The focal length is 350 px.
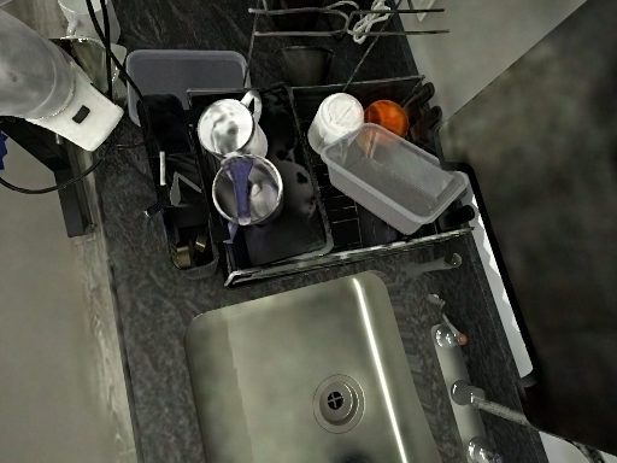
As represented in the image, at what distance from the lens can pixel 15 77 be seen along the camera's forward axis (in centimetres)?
27.7

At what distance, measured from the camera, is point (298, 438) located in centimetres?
71.5

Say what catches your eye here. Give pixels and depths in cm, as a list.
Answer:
- clear plastic container (424, 187): 55.7 cm
- white cylindrical container (351, 117): 55.9 cm
- black tapered container (304, 65): 66.3 cm
- purple utensil (242, 168): 46.0 cm
- white cup (227, 133): 54.7 cm

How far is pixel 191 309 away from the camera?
1.923ft

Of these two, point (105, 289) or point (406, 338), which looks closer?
point (406, 338)

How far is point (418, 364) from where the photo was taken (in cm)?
65.8

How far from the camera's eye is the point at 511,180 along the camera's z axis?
29.5 cm

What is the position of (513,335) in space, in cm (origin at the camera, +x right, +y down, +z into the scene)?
(34.7, 17.6, 59.4)

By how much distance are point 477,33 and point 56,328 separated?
1537 millimetres

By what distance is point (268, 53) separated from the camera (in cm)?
72.9

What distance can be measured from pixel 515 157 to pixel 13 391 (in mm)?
1617

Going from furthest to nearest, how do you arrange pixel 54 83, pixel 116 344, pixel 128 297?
pixel 116 344
pixel 128 297
pixel 54 83

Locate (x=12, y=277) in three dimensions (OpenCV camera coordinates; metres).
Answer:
(-1.077, 0.169, 1.281)

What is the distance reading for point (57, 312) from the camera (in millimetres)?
1290

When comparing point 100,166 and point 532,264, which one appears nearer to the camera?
point 532,264

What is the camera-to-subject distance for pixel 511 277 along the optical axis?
310 millimetres

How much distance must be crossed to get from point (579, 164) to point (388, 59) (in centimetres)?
58.8

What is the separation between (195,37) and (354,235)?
1.644ft
